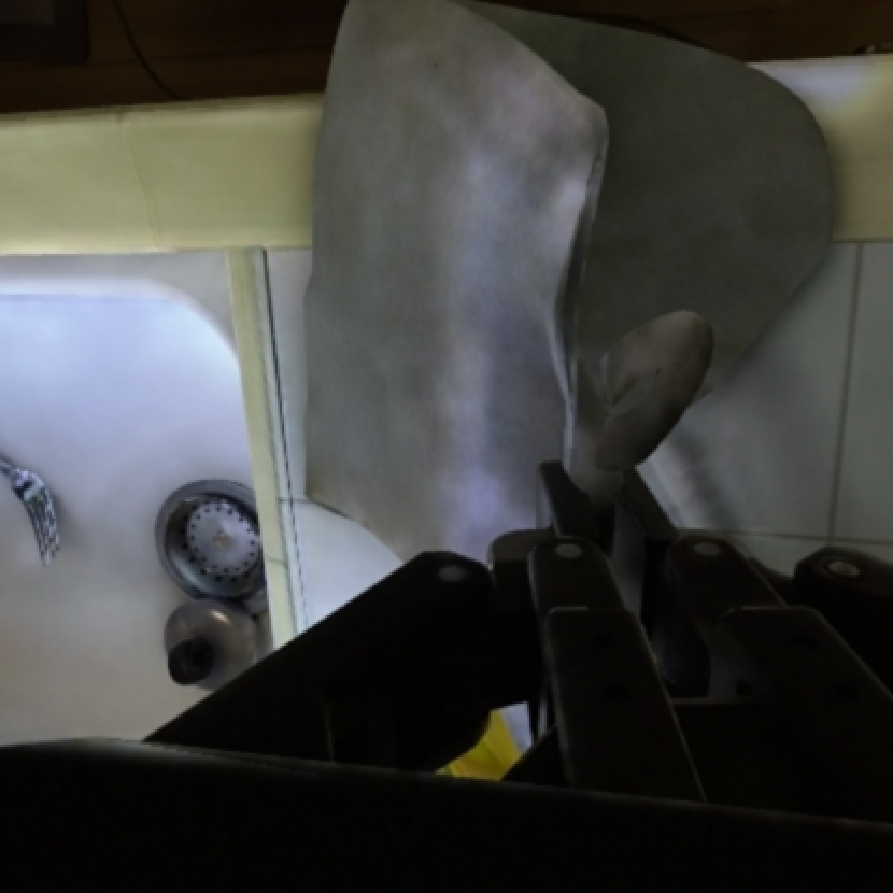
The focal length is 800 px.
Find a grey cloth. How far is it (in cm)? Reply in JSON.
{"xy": [586, 190], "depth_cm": 14.1}
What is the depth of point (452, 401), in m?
0.203
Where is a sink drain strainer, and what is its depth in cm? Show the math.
Location: (224, 564)
Opposite edges: (213, 497), (213, 596)
Apparent span = 596 - 497 = 99 px
True span ≈ 7.7 cm
Distance from the camera = focal length * true span / apparent span = 800 * 7.7 / 99 = 62.2 cm
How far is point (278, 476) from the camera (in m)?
0.344
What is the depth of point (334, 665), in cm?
9.4
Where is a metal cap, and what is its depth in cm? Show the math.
Location: (224, 635)
Opposite edges: (164, 643), (259, 643)
Apparent span = 259 - 164 = 95 px
True span ≈ 7.3 cm
Distance from the camera = focal length * true span / apparent span = 800 * 7.3 / 95 = 61.5 cm
